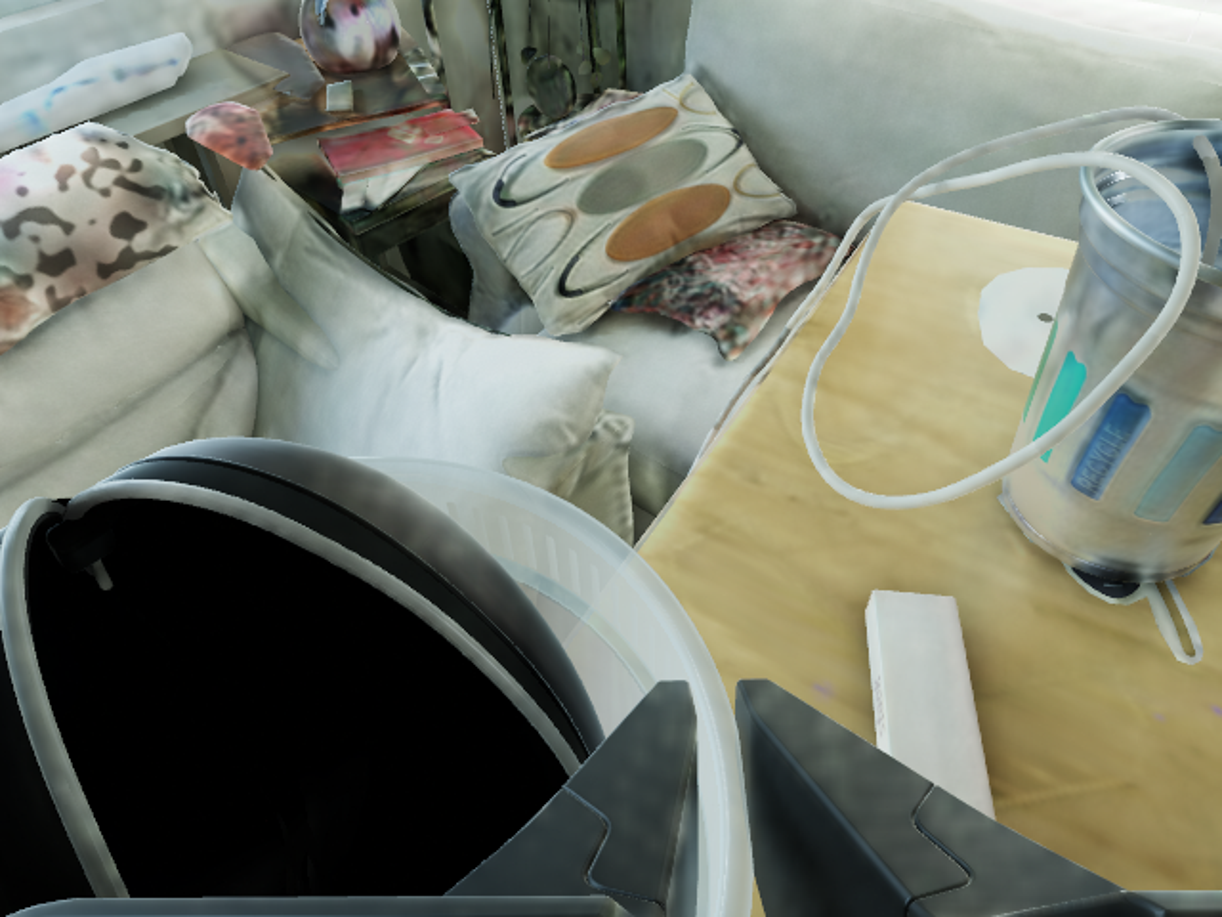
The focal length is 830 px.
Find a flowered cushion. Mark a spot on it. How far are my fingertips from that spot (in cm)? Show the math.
Where the fingertips would meet: at (705, 721), depth ≈ 10.6 cm
Flowered cushion: at (119, 203), depth ≈ 105.6 cm
Ahead = object depth - fingertip depth = 105.6 - 10.6 = 95.0 cm
Right of the fingertips ≈ -63.8 cm
Down from the fingertips ≈ -35.8 cm
Total distance = √(ahead² + right² + down²) = √(95.0² + (-63.8)² + (-35.8)²) = 119.9 cm
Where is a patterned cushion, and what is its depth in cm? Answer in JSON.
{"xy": [583, 207], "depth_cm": 120.0}
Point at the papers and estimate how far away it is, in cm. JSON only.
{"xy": [379, 186], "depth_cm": 130.8}
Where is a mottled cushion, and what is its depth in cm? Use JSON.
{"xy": [718, 297], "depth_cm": 120.2}
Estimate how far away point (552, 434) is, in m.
0.888
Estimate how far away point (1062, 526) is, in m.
0.279
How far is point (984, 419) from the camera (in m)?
0.341
